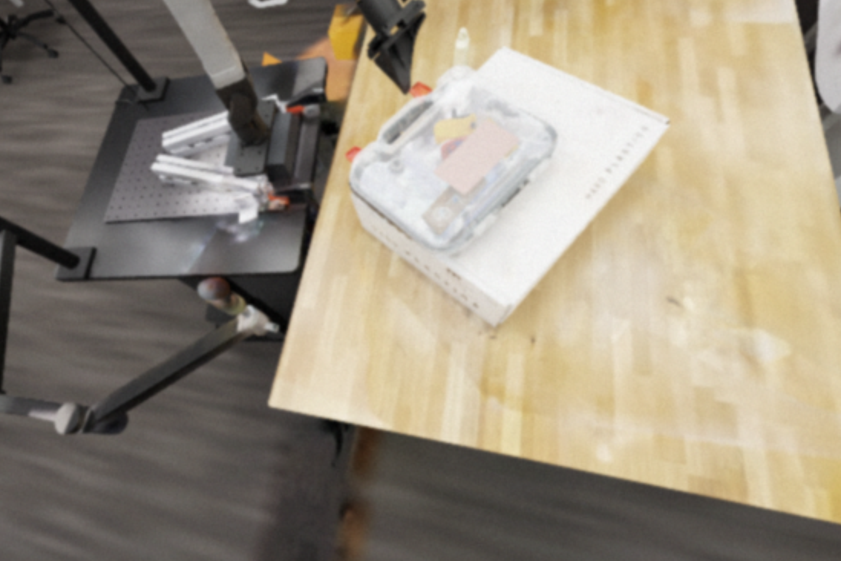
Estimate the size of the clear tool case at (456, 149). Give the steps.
Physical span ≈ 27.5 cm
Endpoints: (387, 220), (513, 92)
Apparent span = √((513 - 387)² + (220 - 92)²) = 180 px
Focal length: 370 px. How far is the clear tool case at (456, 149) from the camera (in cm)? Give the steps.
Depth = focal length · physical span / apparent span = 370 · 27.5 / 180 = 56.5 cm
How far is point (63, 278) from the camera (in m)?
0.83
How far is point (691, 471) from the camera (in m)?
0.53
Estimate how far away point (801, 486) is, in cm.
49.8
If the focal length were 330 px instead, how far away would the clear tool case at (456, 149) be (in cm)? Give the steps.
Depth = focal length · physical span / apparent span = 330 · 27.5 / 180 = 50.4 cm
